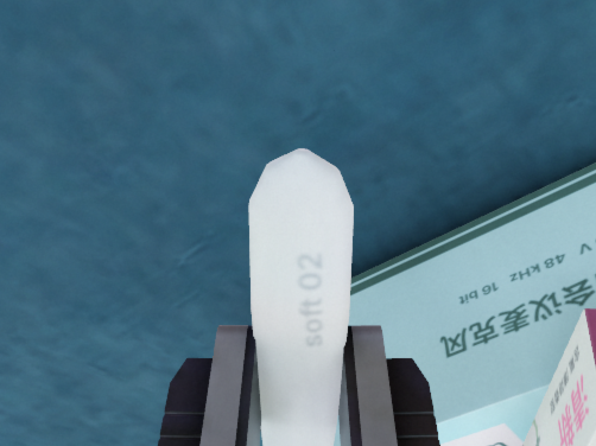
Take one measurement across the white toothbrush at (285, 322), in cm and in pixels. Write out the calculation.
Real span: about 1.5 cm
Opposite edges: (251, 322), (349, 322)
Span in pixels = 349 - 251 = 98 px
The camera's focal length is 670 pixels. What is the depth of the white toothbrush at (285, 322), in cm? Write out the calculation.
Distance from the camera = focal length * real span / span in pixels = 670 * 1.5 / 98 = 10.3 cm
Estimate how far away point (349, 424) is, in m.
0.098
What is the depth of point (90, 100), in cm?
24.8
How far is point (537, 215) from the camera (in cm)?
26.1
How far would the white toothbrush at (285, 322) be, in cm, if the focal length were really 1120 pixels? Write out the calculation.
Distance from the camera = focal length * real span / span in pixels = 1120 * 1.5 / 98 = 17.1 cm
